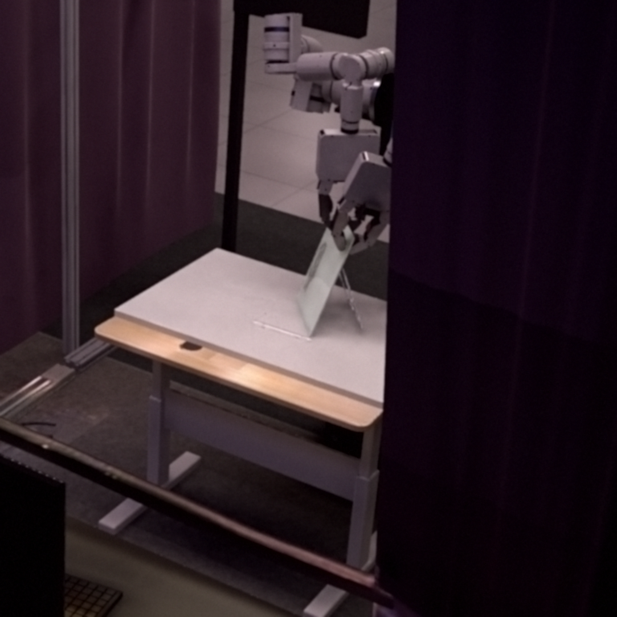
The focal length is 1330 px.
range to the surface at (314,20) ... 4.51 m.
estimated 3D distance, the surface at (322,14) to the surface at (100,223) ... 1.14 m.
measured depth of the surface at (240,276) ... 3.77 m.
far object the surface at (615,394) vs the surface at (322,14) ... The surface at (322,14).
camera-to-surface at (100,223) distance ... 4.91 m.
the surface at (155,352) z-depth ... 3.39 m.
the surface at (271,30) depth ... 3.48 m.
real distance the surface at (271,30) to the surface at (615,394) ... 1.77 m.
